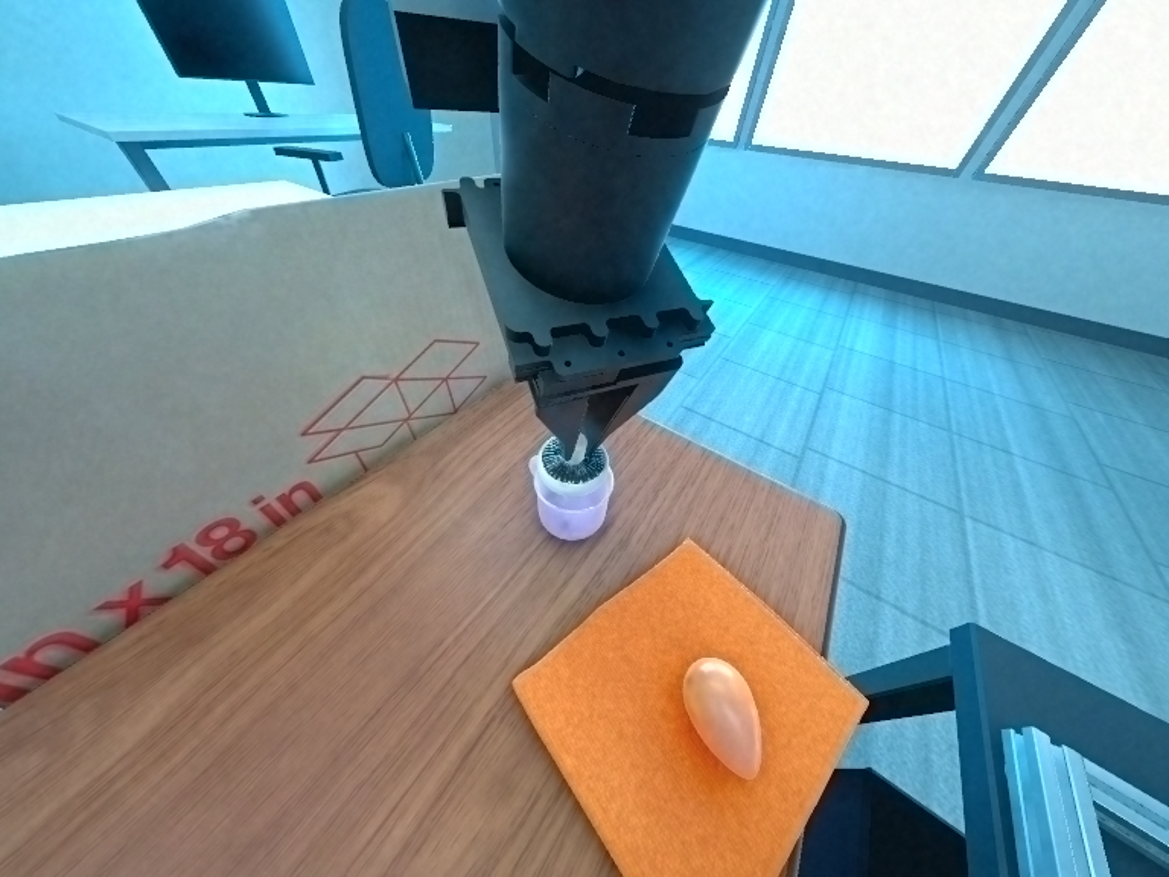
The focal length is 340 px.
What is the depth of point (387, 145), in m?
1.434
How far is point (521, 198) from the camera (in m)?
0.094
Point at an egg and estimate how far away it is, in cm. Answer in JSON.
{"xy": [713, 695], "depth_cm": 15.2}
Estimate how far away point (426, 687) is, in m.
0.178
